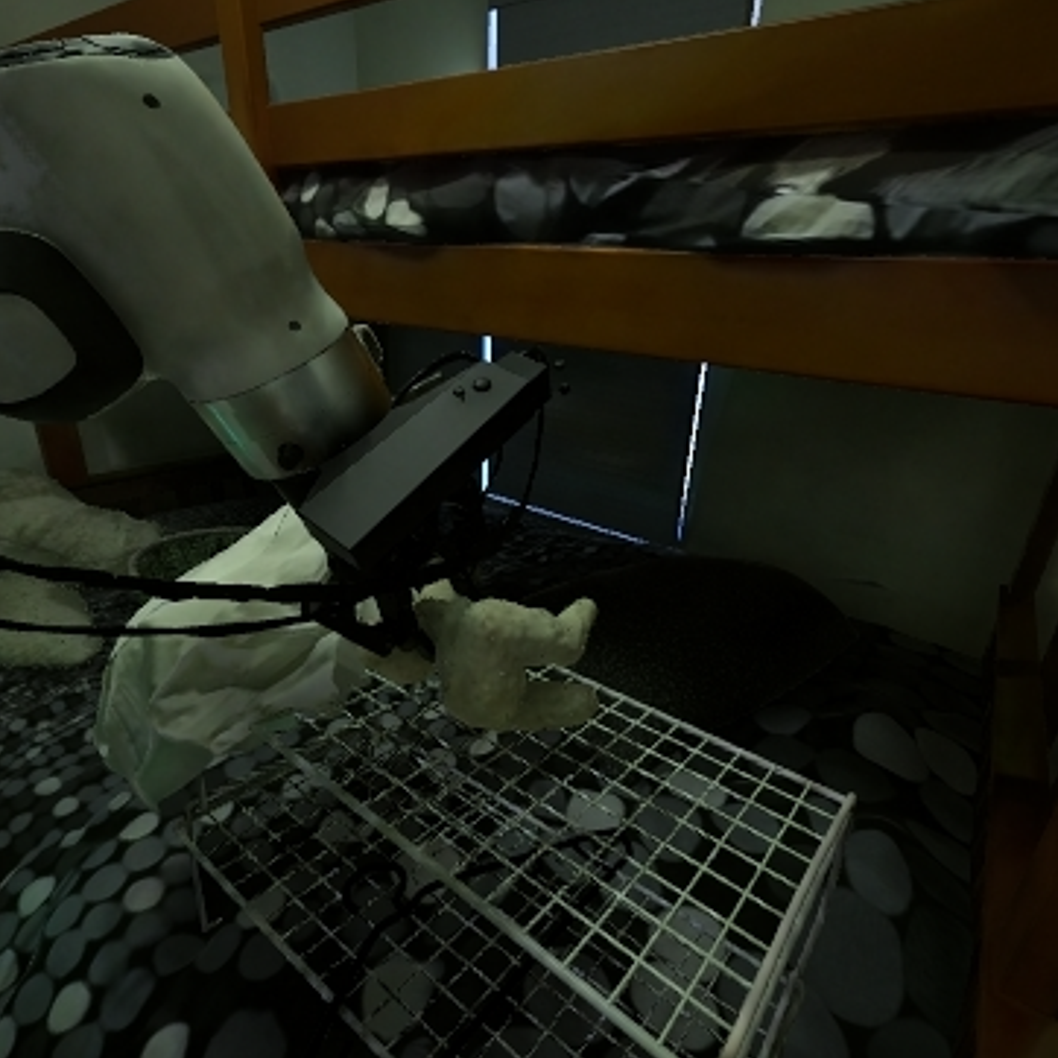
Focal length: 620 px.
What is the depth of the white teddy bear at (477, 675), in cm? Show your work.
True size ≈ 8.3 cm
Edges: (470, 727), (488, 599)
Apparent size = √((488 − 470)² + (727 − 599)²) = 129 px
Depth = focal length × true size ÷ apparent size = 620 × 8.3 ÷ 129 = 39.9 cm
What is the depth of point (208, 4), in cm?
77.6
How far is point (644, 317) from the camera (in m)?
0.567
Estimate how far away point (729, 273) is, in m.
0.513
